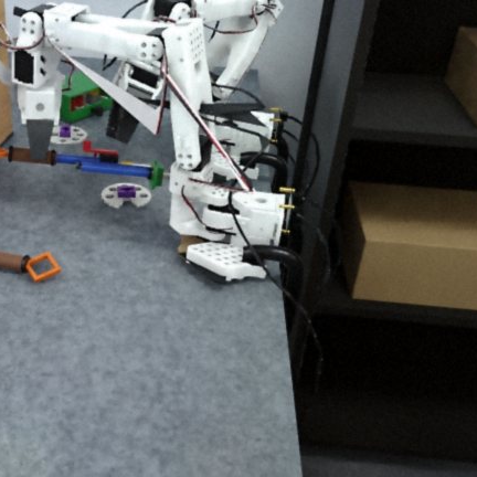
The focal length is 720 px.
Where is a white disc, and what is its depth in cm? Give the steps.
Location: (129, 191)
Edges: (101, 195), (150, 195)
Apparent size = 150 − 101 = 49 px
True size ≈ 6.3 cm
Depth = focal length × true size ÷ apparent size = 720 × 6.3 ÷ 49 = 92.6 cm
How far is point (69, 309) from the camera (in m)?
0.723
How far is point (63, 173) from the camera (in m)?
0.971
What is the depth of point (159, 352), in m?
0.673
